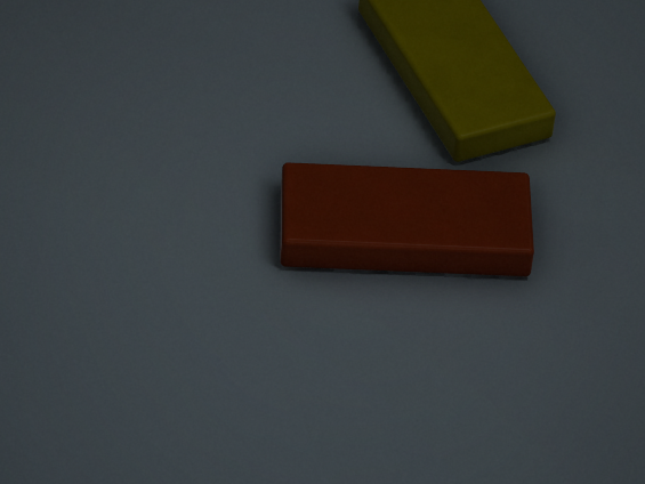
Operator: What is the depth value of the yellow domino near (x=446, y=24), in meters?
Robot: approx. 0.629 metres
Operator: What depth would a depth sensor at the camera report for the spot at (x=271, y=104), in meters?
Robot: approx. 0.622 metres
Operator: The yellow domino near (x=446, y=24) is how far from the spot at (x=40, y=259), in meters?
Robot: approx. 0.090 metres
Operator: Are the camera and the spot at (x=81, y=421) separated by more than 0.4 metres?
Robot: yes
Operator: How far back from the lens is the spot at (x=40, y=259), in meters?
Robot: approx. 0.592 metres
